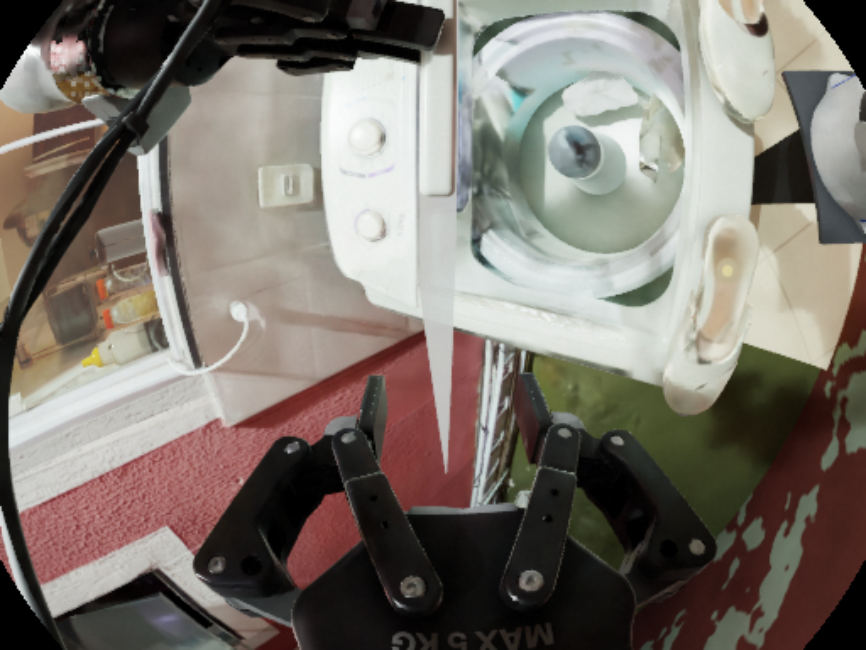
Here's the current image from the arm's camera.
Q: Could you tell me how far to the left or right the cream sandal at (716, 324) is from the fingers?
A: From here, 324 millimetres right.
Q: Could you tell me how far to the left or right the spot at (435, 24) is from the fingers?
A: From here, 7 millimetres left.
Q: Could you tell me how far to the left or right the spot at (406, 225) is from the fingers?
A: From here, 50 millimetres left.
Q: To line the hand up with the spot at (454, 7), how far left or right, and how far up or down?
A: Jog 1 millimetre right and 178 millimetres up.
Q: To point directly at the spot at (435, 24), which way does the arm need to shift in the wrist camera view, upward or downward?
A: Up from the camera's view.
Q: What's the approach distance from the fingertips to the cream sandal at (716, 324)?
A: Estimated 144 millimetres.
